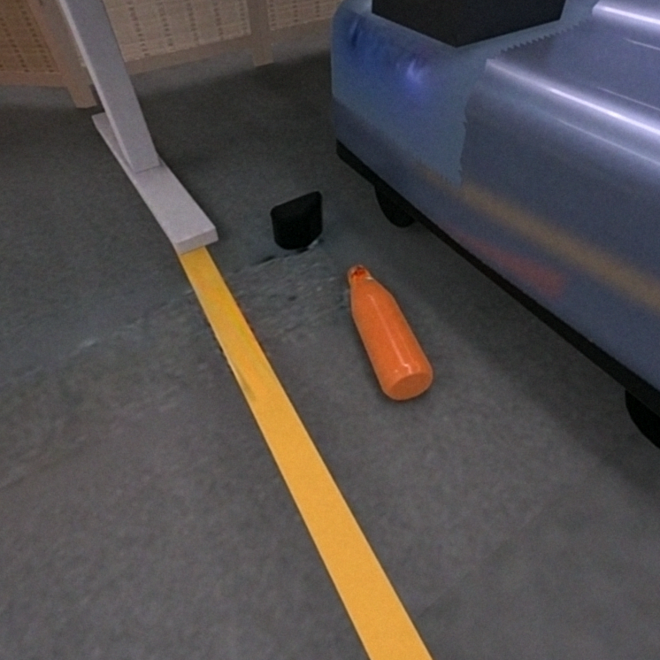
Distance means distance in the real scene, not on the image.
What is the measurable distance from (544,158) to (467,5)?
154 millimetres

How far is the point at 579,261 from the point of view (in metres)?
0.382

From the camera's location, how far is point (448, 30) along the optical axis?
0.403 m

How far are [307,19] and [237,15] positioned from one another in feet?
0.685

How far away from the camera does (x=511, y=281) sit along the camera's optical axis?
470 millimetres

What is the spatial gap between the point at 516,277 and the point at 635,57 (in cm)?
21.3

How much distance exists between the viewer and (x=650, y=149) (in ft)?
1.013

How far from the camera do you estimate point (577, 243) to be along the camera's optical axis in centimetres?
37.6

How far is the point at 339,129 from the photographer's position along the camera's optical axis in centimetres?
65.5

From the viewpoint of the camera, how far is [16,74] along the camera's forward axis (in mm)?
1051

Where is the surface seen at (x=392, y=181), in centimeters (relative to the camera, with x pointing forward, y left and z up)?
(58.3, -8.4, 20.1)

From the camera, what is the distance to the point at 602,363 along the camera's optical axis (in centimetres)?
42.0

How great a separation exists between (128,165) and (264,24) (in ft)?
2.124

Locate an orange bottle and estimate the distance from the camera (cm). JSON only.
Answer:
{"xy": [386, 321], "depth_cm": 52.1}

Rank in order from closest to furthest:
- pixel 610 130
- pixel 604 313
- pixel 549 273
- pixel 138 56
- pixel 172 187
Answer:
pixel 610 130, pixel 604 313, pixel 549 273, pixel 172 187, pixel 138 56

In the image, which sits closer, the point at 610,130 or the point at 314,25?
the point at 610,130

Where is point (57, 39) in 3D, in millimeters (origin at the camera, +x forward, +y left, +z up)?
(974, 616, 659)
